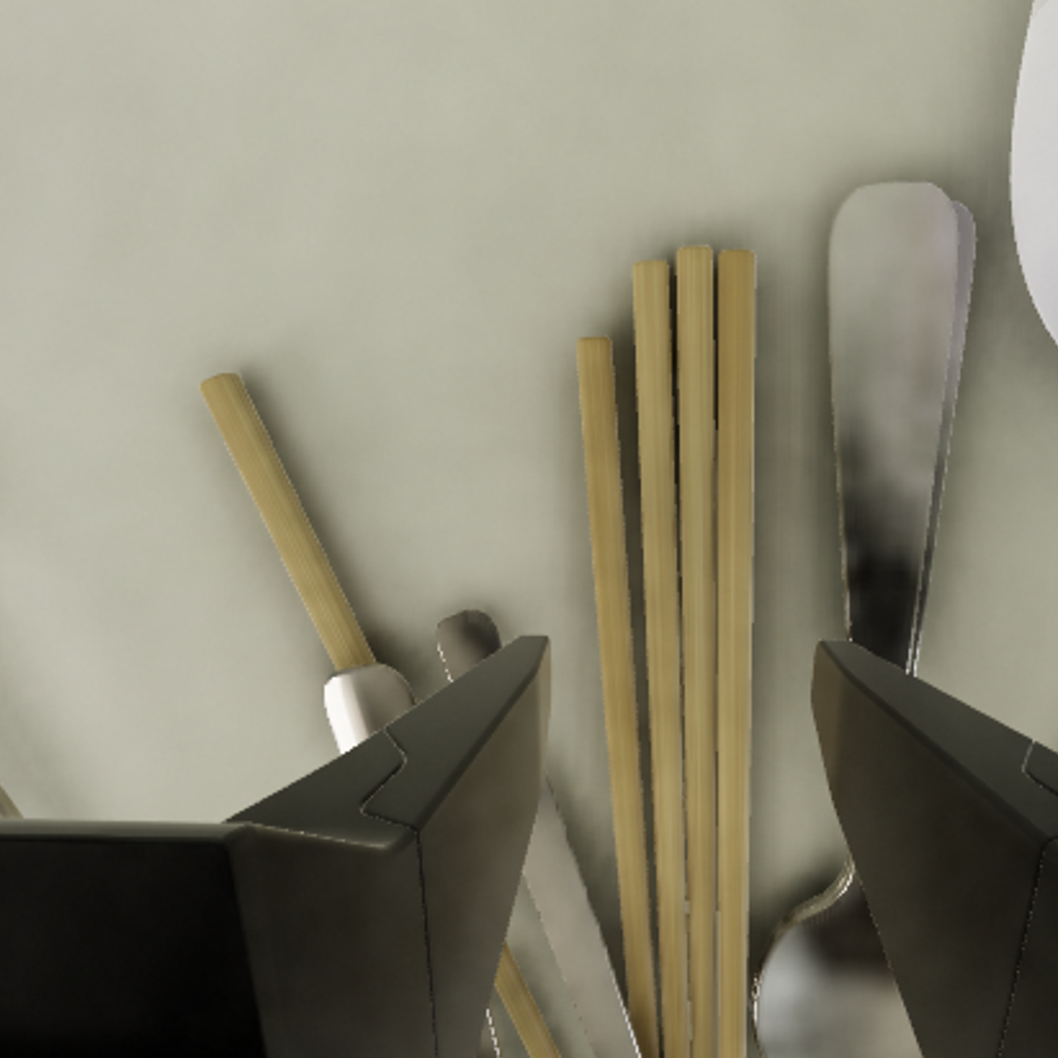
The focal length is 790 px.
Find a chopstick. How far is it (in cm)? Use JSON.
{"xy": [307, 549], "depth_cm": 13.9}
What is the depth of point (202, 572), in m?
0.147
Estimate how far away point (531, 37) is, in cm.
12.5
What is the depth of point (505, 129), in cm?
12.8
